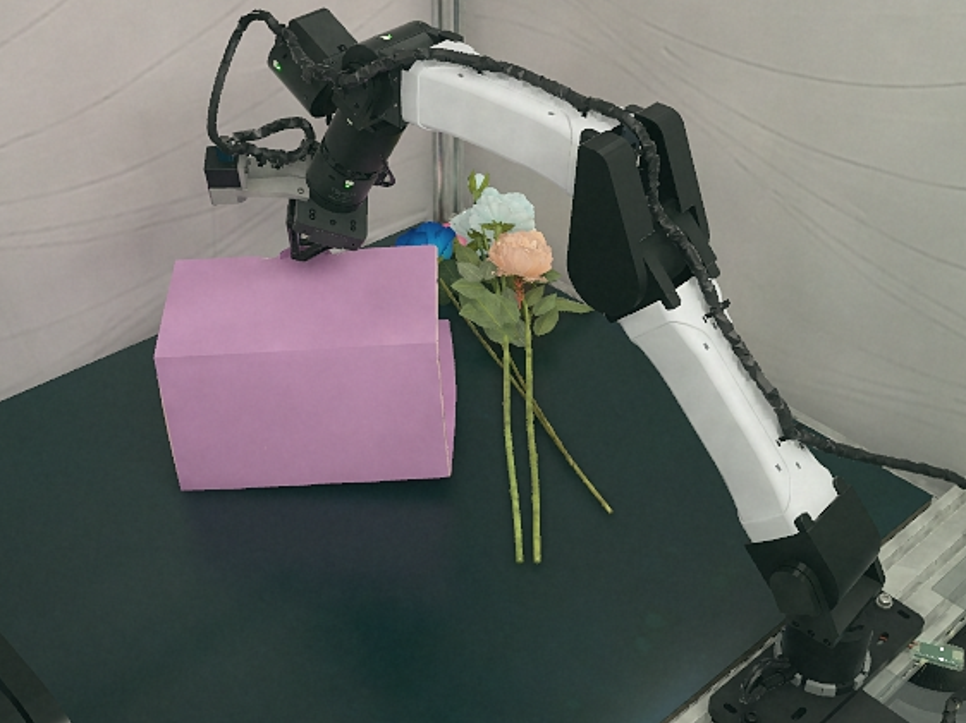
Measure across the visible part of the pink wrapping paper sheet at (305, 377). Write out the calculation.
Real size ≈ 21.1 cm
Opposite edges: (299, 261), (311, 484)
Apparent size = sqrt((311 - 299)^2 + (484 - 261)^2) = 223 px
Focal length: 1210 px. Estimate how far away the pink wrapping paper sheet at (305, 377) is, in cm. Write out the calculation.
Depth = focal length * real size / apparent size = 1210 * 21.1 / 223 = 114.5 cm
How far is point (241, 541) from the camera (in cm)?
107.7
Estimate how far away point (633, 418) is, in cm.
122.1
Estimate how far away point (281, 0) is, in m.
1.276
